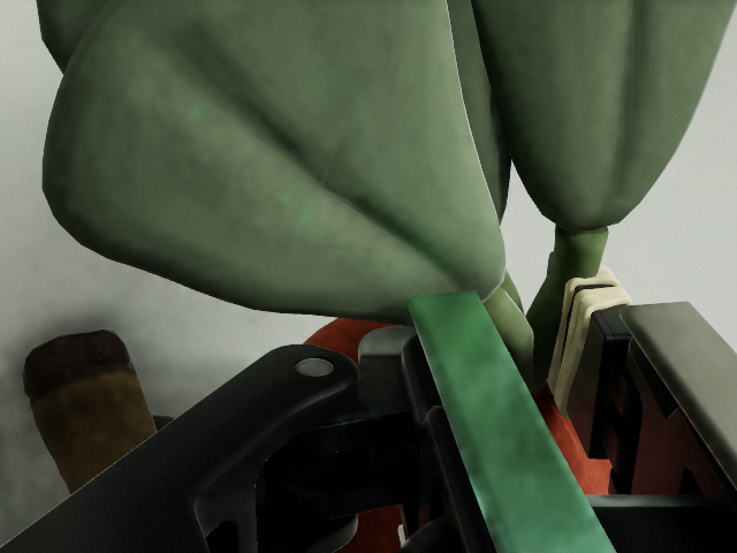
Prompt: what depth is the point at (176, 368) at
(in millimetres) Say it as you would aloud.
Response: Two hundred fifty-five millimetres.

Prompt: For this image, determine the depth of the point at (69, 413). (in millimetres) Say it as you would aloud.
Response: Two hundred twenty millimetres.

Prompt: whether the point at (661, 144) is farther from the viewer than the point at (247, 322)
(Y/N)
Response: N.

Prompt: i need the depth for the point at (303, 456)
(in millimetres) Say it as you would aloud.
Response: One hundred twenty-one millimetres.

Prompt: The point at (108, 271) — depth? (in millimetres) Say it as you would aloud.
Response: Two hundred twenty-six millimetres.

Prompt: what depth is the point at (107, 366) at
(in millimetres) Say it as you would aloud.
Response: Two hundred twenty-five millimetres.

